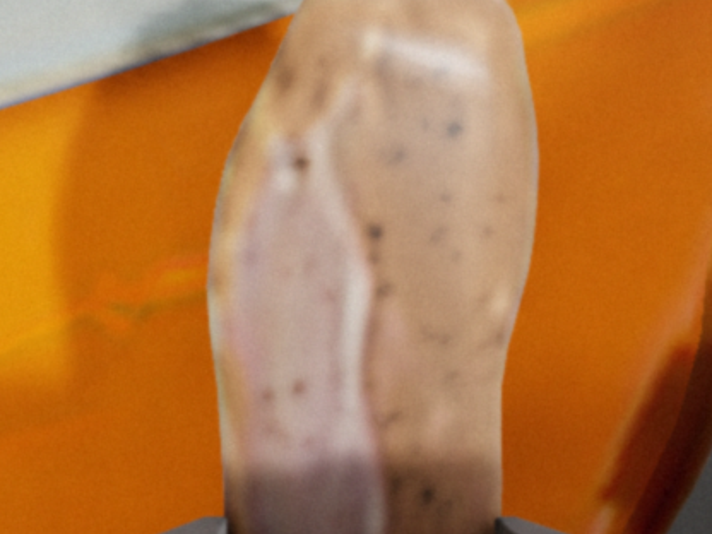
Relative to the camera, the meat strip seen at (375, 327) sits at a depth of 0.204 metres.
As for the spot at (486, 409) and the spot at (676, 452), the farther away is the spot at (676, 452).
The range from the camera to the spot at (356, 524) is 0.208 metres.
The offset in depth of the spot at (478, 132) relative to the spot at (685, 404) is -0.094 metres.
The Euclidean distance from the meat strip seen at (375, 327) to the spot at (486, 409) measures 0.015 metres.
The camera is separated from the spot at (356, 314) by 0.204 metres.
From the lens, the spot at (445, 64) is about 0.200 metres away.
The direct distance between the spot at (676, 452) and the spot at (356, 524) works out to 0.100 metres.
